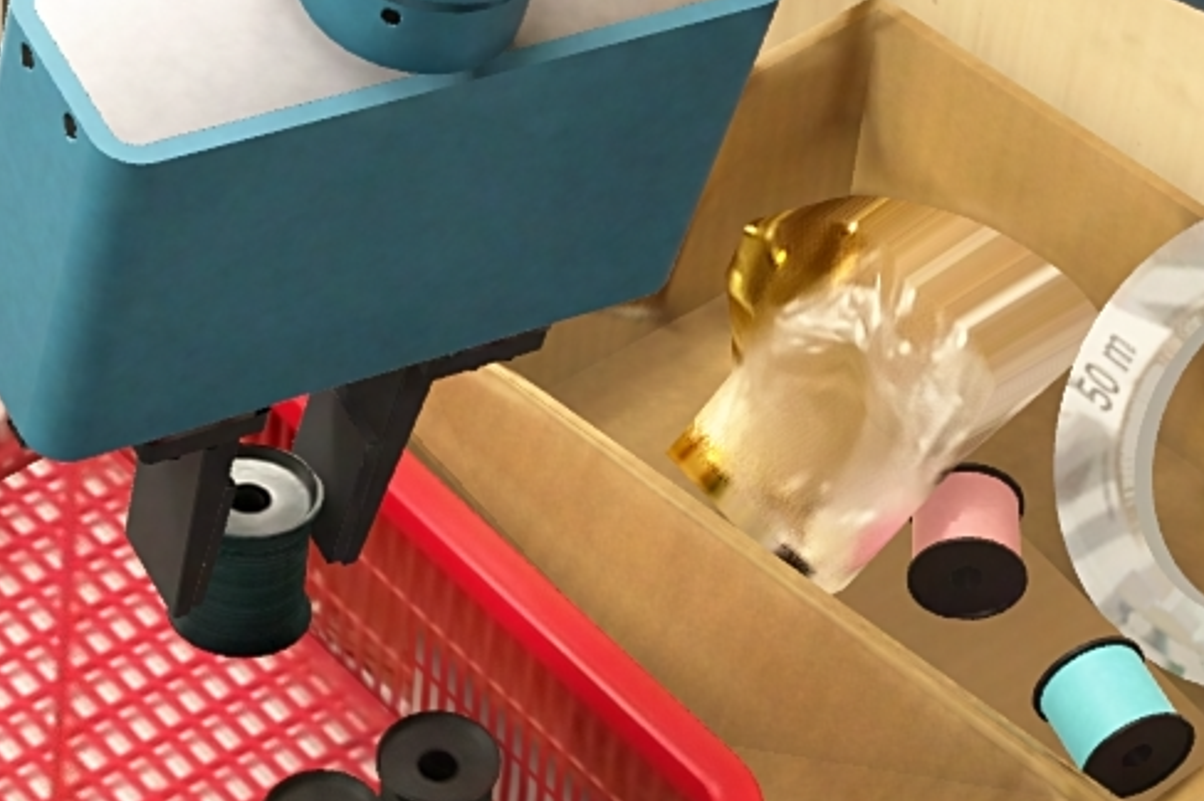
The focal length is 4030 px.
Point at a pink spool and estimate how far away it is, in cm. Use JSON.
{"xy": [960, 562], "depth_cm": 97.6}
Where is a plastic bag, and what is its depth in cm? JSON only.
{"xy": [911, 372], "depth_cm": 97.1}
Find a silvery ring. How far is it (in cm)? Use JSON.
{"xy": [1185, 641], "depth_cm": 99.0}
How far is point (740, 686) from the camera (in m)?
0.933
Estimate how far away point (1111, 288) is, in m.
1.043
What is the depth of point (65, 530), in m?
1.057
